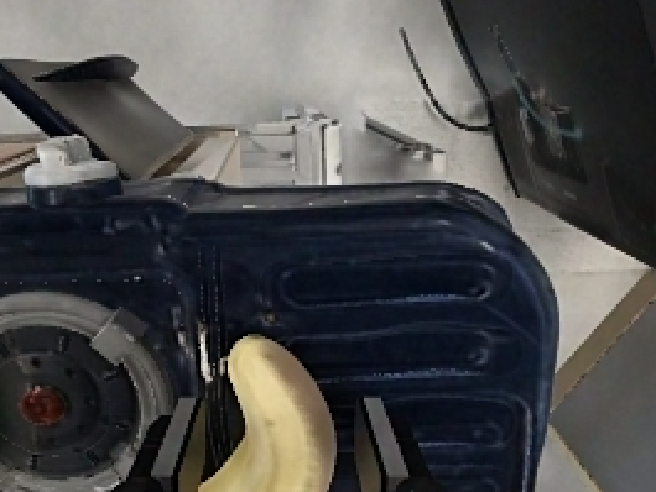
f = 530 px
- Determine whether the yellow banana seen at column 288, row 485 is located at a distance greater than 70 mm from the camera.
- yes
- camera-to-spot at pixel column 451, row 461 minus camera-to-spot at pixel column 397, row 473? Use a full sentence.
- How much farther the spot at pixel column 451, row 461 is than the spot at pixel column 397, row 473 from the camera: 76 mm.
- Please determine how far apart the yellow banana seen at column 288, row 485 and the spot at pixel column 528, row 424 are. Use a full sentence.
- Measured point to point, the yellow banana seen at column 288, row 485 and the spot at pixel column 528, row 424 are 93 mm apart.
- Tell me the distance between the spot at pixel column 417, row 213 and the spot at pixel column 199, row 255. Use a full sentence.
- In the real scene, the spot at pixel column 417, row 213 and the spot at pixel column 199, row 255 are separated by 71 mm, point to point.
